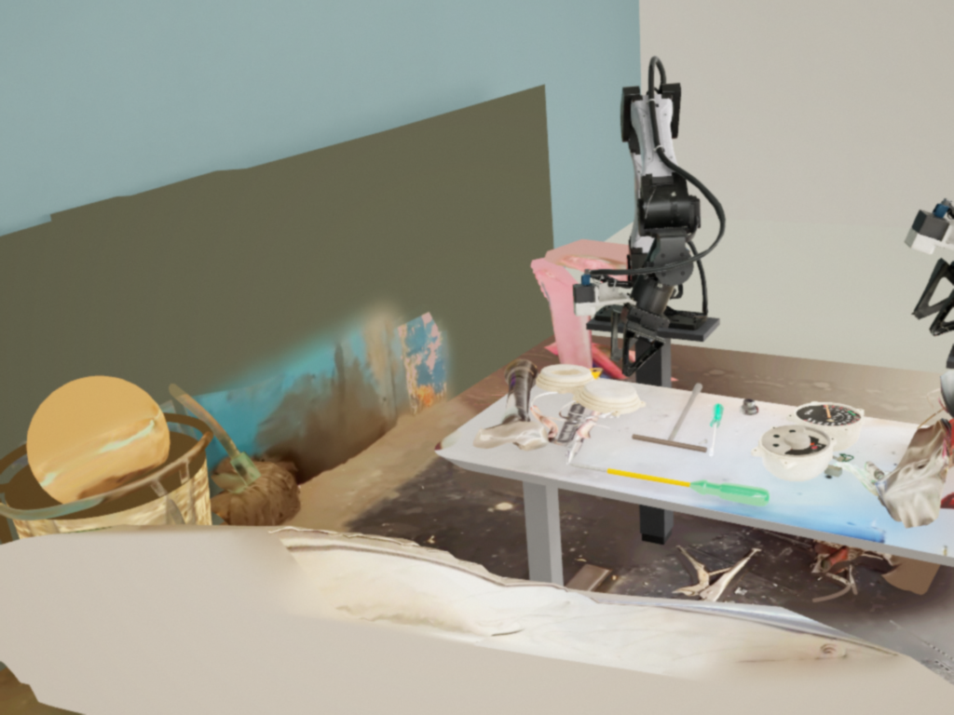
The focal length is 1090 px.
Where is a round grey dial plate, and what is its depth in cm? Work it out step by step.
Pixel: (777, 443)
Edge pixels: (761, 440), (830, 440)
Apparent size = 830 - 761 = 69 px
Physical size ≈ 8.8 cm
Distance from the camera = focal length × physical size / apparent size = 1090 × 8.8 / 69 = 139.0 cm
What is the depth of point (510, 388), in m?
1.731
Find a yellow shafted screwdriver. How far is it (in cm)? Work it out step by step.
Pixel: (745, 496)
Edge pixels: (570, 465), (770, 498)
Apparent size = √((770 - 570)² + (498 - 465)²) = 203 px
Physical size ≈ 27.5 cm
Distance from the camera = focal length × physical size / apparent size = 1090 × 27.5 / 203 = 147.7 cm
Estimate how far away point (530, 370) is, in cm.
178.5
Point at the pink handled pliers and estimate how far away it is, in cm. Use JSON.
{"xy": [582, 429], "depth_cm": 161.8}
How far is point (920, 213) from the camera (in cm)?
134.5
